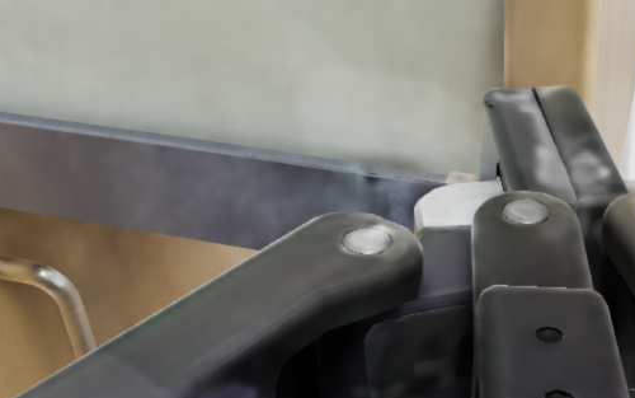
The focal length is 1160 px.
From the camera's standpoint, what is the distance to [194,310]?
11.1cm

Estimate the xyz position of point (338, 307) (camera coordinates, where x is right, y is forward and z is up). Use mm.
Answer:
(2, 115, -11)

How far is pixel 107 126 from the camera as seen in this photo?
1.096 ft

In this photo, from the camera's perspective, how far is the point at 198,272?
588 mm

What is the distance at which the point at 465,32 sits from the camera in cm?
27.5

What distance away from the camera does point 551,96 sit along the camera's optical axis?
0.532 feet

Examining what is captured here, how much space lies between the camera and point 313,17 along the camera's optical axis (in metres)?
0.287

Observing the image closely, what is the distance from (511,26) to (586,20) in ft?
0.050

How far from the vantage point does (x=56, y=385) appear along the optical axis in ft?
0.330

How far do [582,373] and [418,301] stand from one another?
0.030 meters

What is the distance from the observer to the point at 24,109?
0.344 m

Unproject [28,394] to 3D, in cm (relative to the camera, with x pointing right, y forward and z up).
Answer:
(-2.5, 10.0, -1.7)

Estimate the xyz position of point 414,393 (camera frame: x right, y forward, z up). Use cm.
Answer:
(1.1, 12.6, -2.1)

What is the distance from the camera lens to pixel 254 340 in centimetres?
10.7
